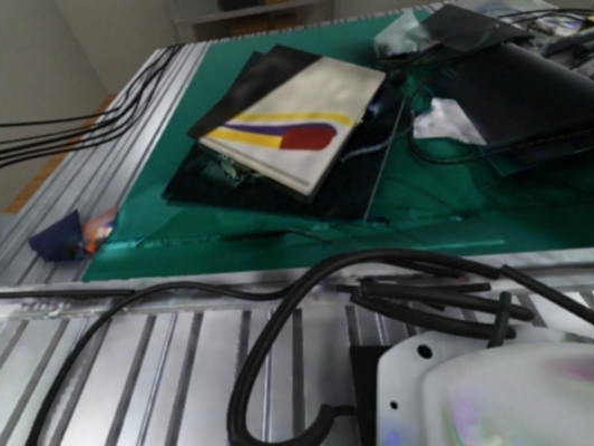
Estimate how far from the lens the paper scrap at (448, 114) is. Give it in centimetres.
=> 47.1cm.
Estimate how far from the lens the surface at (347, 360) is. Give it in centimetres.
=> 19.9cm.
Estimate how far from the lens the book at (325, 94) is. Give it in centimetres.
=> 37.0cm.
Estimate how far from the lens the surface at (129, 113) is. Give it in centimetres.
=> 64.5cm.
